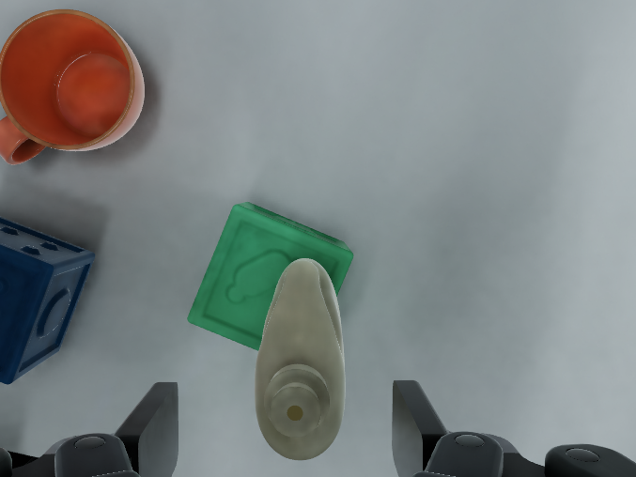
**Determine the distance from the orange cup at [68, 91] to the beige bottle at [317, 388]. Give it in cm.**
Approx. 20.6 centimeters

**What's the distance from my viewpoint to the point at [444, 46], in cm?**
Approx. 30.1 centimeters

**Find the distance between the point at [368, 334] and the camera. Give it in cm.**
Approx. 31.2 centimeters

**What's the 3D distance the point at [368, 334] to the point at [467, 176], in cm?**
Approx. 9.2 centimeters

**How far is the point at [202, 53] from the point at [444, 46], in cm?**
Approx. 11.8 centimeters

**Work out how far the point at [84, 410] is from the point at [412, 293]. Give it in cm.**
Approx. 17.6 centimeters

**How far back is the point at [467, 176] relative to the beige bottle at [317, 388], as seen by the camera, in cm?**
Approx. 13.5 centimeters

